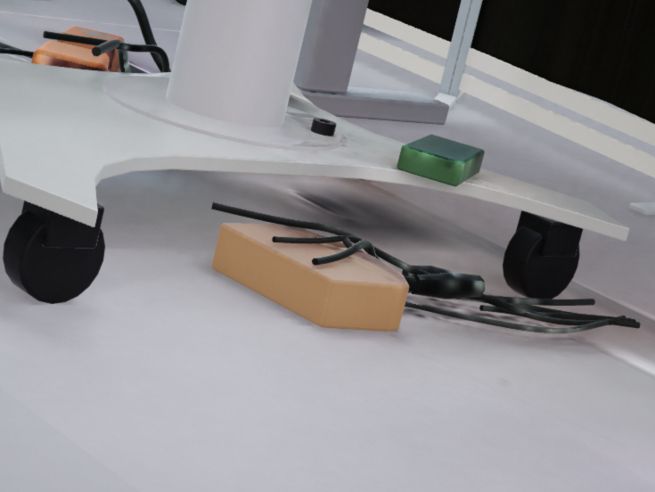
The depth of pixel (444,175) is 1.96 m.
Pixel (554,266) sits 2.02 m from the camera.
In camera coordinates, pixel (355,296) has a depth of 1.76 m.
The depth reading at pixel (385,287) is 1.77 m.
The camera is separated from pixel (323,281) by 1.75 m.
